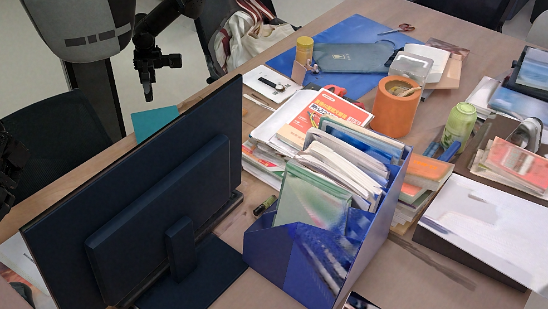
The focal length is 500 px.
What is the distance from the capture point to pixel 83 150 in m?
1.520

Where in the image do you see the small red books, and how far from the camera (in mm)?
(532,163), 1342 mm

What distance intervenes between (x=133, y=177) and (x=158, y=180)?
82mm

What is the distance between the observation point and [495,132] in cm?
149.7

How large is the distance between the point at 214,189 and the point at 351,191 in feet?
1.100

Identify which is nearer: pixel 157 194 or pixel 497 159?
pixel 157 194

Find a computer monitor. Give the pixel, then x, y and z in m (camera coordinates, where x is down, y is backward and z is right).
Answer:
[140,232], at (0.156, -0.997, -0.270)

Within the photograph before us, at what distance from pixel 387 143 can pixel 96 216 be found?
0.653m

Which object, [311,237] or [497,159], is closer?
[311,237]

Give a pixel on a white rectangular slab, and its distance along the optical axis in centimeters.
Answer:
[498, 228], 121.3 centimeters

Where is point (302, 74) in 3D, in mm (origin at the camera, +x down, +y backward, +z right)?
(-289, -1791, 102)

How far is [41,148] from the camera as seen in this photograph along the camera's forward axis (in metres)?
1.430

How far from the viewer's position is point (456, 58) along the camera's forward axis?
6.242 ft

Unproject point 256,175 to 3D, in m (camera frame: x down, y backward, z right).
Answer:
(0.062, -1.467, -0.052)

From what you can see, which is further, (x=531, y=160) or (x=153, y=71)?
(x=153, y=71)

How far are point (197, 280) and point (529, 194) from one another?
889mm

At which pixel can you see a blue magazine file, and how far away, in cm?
(313, 255), 105.2 cm

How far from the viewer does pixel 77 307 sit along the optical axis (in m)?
0.988

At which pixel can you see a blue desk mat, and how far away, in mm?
(358,25), 2171 mm

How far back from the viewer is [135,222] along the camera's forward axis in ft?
3.175

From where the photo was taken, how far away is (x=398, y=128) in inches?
62.91

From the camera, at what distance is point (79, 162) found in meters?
1.517
